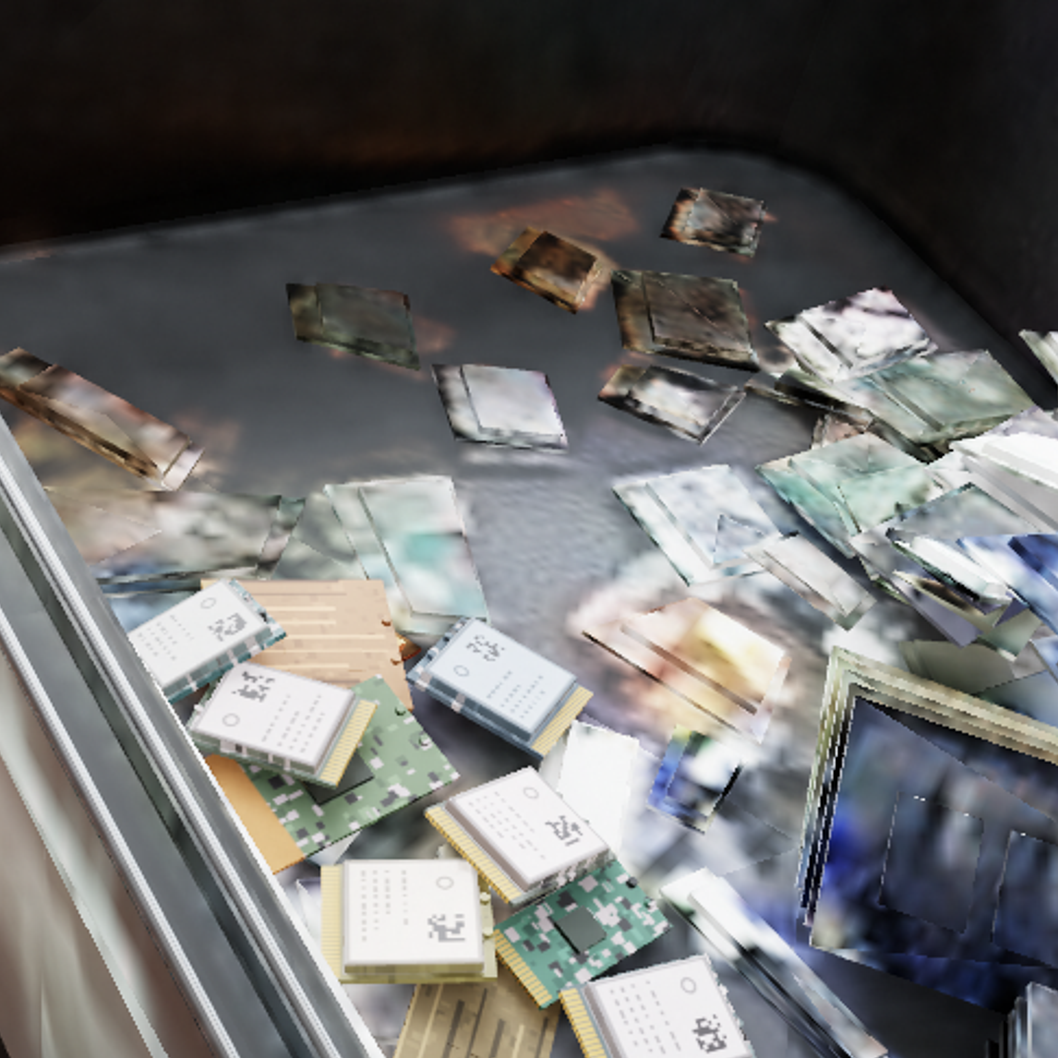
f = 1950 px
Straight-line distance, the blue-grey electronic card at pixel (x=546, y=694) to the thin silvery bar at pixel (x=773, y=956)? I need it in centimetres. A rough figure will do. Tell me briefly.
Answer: Approximately 5 centimetres.
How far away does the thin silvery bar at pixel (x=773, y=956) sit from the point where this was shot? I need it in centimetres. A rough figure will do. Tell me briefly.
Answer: 27 centimetres or so.
